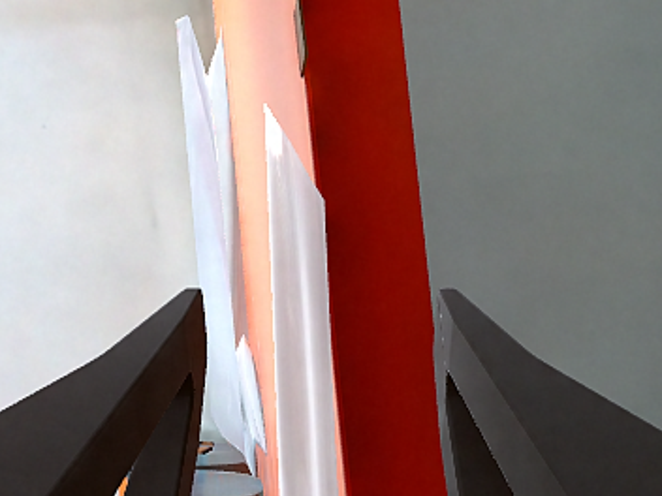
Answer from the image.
| nearest to cam (the clear plastic bag @ (298, 446)|point (149, 371)) | Point (149, 371) |
| farther one between point (76, 412) and point (232, 485) | Point (232, 485) |
| point (53, 434) distance from lens | 85 mm |
| point (459, 434) rearward offset from point (615, 410) | 38 mm |
| point (121, 367) depth (from camera) | 103 mm |
| 3D distance between the clear plastic bag @ (298, 446) and point (615, 410) | 127 mm |
| true distance point (53, 434) to point (459, 434) | 64 mm |
